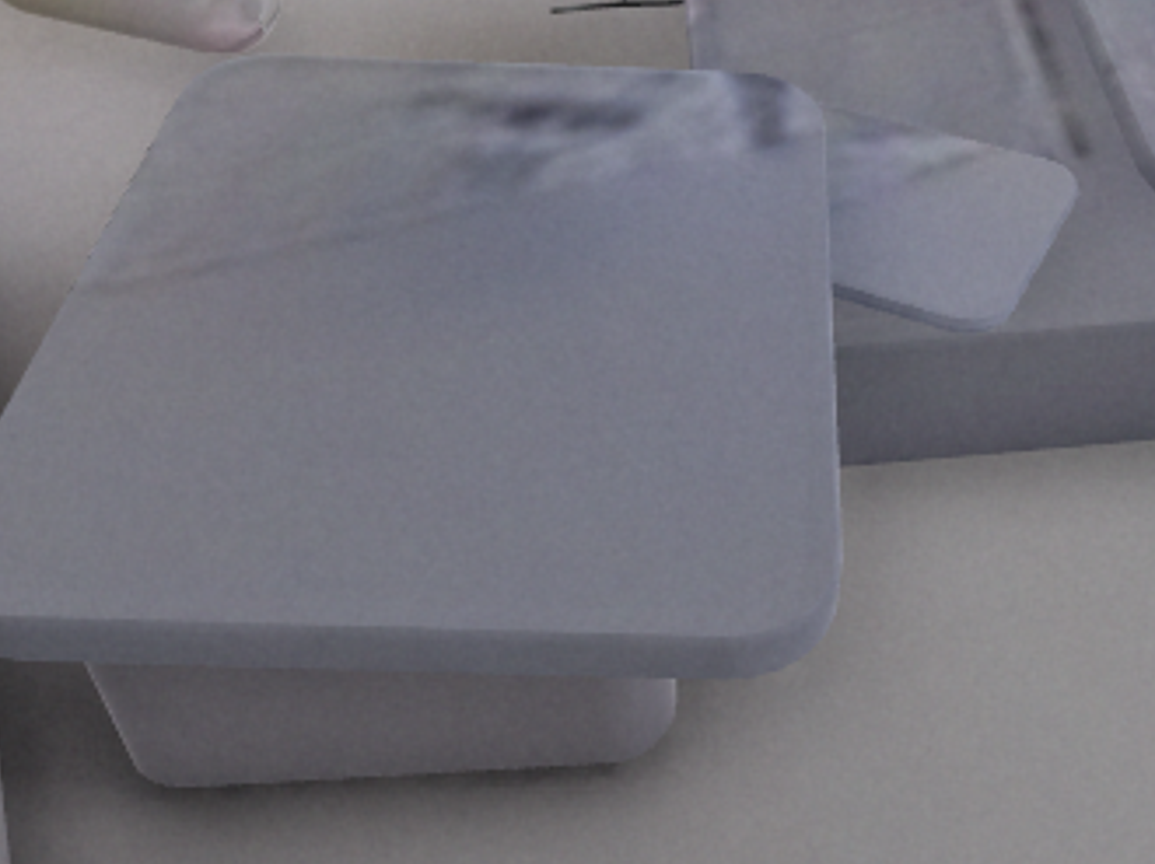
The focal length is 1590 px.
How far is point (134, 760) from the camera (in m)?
0.142
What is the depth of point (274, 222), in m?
0.155
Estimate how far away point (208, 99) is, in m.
0.171
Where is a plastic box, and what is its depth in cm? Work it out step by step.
Pixel: (327, 386)
Edge pixels: (35, 353), (835, 376)
Apparent size = √((835 - 35)² + (376 - 353)²) = 800 px
Physical size ≈ 6.9 cm
Distance = focal length × physical size / apparent size = 1590 × 6.9 / 800 = 13.7 cm
